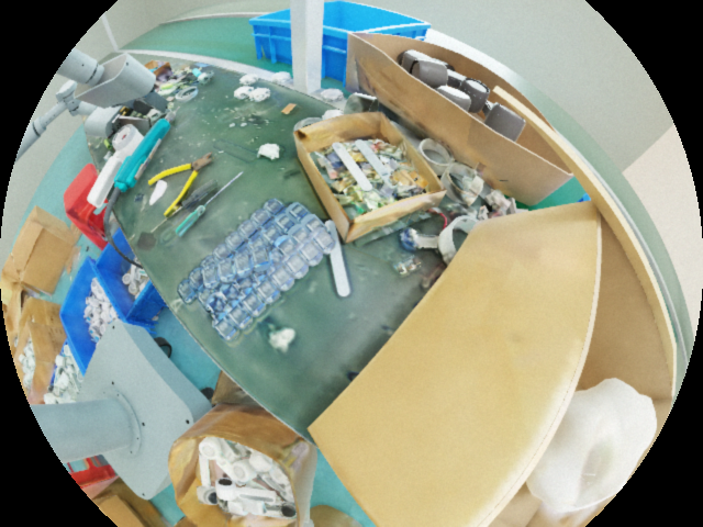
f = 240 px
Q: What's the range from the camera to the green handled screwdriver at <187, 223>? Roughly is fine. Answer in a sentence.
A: The camera is separated from the green handled screwdriver at <187, 223> by 0.26 m.
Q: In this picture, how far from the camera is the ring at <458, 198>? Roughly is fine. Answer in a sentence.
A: Relative to the camera, the ring at <458, 198> sits at a depth of 0.32 m.
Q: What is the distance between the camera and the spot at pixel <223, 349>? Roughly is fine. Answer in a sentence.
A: From the viewpoint of this photo, the spot at pixel <223, 349> is 0.23 m away.
